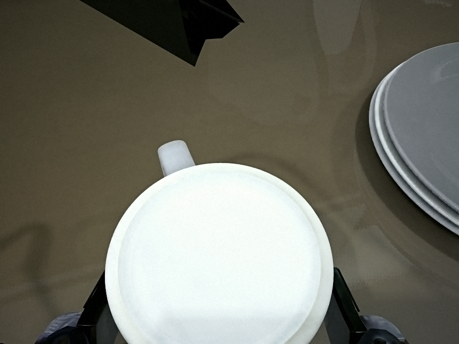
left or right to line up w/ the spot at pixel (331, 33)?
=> Looks like right.
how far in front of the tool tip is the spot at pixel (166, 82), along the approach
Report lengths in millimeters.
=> Still 188 millimeters.
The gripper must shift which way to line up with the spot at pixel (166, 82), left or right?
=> Left!
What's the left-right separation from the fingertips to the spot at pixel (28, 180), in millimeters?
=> 146 millimeters left or so.
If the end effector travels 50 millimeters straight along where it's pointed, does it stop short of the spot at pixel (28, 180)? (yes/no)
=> Yes
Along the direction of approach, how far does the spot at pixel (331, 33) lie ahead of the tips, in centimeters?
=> 25.1 centimeters.
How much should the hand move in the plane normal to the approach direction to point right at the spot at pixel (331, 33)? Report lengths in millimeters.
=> Move the gripper 109 millimeters right and 107 millimeters up.
